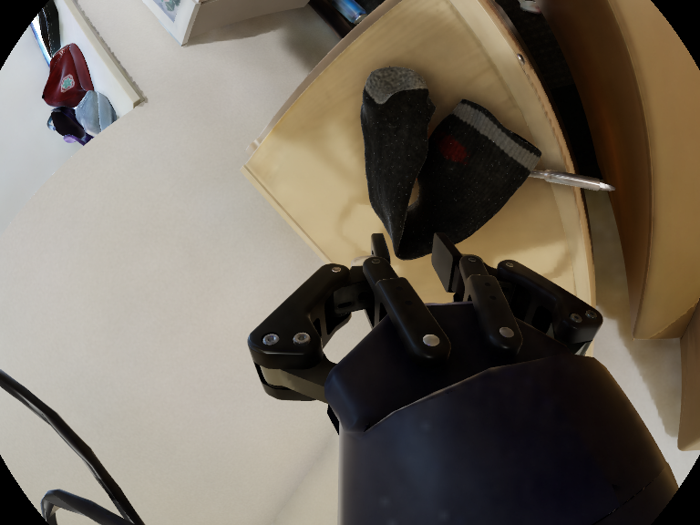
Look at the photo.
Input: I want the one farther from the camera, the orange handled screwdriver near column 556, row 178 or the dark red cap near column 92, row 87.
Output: The dark red cap.
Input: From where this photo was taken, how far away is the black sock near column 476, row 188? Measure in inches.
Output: 7.2in.
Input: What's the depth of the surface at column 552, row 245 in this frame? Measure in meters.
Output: 0.219m.
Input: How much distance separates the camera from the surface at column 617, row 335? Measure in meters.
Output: 0.320m.
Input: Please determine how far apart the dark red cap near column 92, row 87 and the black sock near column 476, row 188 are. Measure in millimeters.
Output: 819mm.
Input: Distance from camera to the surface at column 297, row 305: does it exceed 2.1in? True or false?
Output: True.
